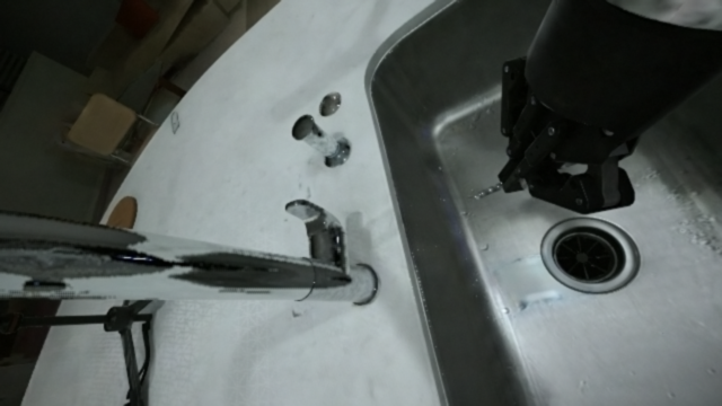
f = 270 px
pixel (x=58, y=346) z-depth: 78.4 centimeters
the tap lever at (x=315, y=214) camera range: 28.8 centimeters
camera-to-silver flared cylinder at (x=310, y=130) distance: 35.4 centimeters
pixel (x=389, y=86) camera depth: 49.9 centimeters
